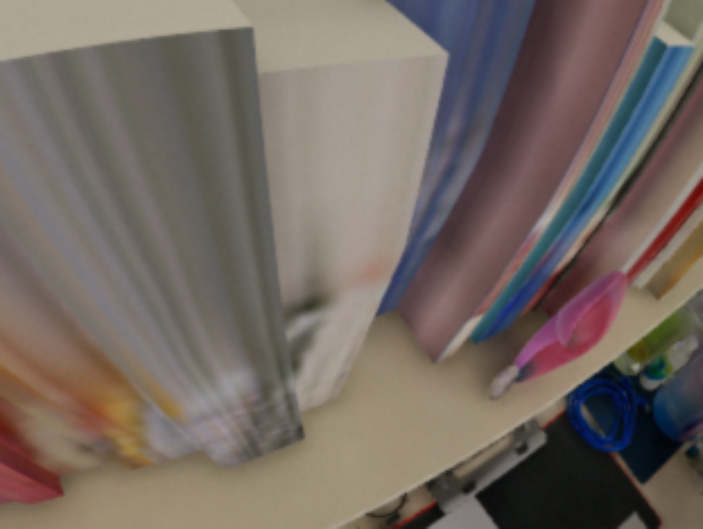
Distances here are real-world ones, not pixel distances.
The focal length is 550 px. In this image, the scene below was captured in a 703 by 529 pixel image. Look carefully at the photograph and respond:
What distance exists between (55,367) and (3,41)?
108 millimetres

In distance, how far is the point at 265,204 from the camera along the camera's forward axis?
113 mm

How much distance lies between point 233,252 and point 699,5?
20.7 cm

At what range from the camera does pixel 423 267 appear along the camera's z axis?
0.305 meters

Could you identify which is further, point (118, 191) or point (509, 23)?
point (509, 23)

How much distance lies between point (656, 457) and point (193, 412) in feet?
3.205

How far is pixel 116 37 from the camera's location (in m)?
0.068

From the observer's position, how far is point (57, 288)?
0.325ft

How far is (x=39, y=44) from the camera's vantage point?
0.064 m

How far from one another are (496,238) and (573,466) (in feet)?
2.436

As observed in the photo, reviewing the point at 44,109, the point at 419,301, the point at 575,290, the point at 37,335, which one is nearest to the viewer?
the point at 44,109

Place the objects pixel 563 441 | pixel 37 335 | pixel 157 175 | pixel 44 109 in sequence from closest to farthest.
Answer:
pixel 44 109, pixel 157 175, pixel 37 335, pixel 563 441

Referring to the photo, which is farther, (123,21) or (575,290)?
(575,290)

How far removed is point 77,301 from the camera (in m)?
0.105

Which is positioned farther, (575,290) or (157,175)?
(575,290)

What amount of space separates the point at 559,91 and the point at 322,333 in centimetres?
13.1

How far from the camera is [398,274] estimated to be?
0.988 feet

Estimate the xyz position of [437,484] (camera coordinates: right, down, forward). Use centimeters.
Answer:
(12.8, 32.8, 77.1)

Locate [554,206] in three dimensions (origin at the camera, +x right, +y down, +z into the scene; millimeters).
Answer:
(89, -24, 229)

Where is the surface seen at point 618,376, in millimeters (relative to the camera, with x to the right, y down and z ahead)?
(509, 223, 963)

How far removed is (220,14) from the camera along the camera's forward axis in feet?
0.256

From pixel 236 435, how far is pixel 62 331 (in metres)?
0.104

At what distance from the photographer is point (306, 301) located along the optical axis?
187 mm
